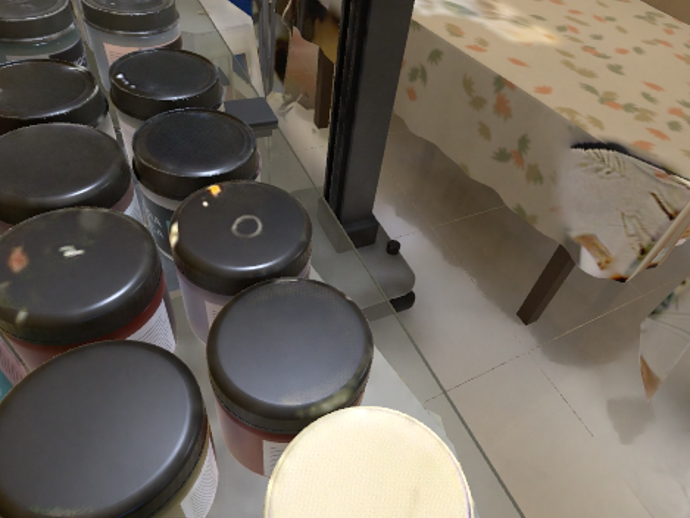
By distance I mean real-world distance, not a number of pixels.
[request] Compute the norm of the vector from point (x=33, y=53) to point (x=6, y=409).
[reply] They're about 29.5 cm apart.
[request] What distance separates point (x=50, y=306) from the camera?
[reply] The camera is 20.3 cm from point (x=50, y=306).
[request] depth of point (x=33, y=53)
[reply] Approximately 36.7 cm.
[request] So how far away from us is point (x=6, y=409) in this picture?
[reply] Around 17.4 cm.
[request] Of the two, point (x=189, y=375) and point (x=24, y=184), which one is farther back?
[reply] I think point (x=24, y=184).
[request] What depth does the camera see point (x=272, y=353) at?
[reply] It's 19.8 cm away.
[request] distance camera point (x=324, y=116)
[reply] About 211.3 cm.
[request] Let me check the distance from point (x=50, y=306) to point (x=189, y=375).
[reply] Somewhere around 6.4 cm.
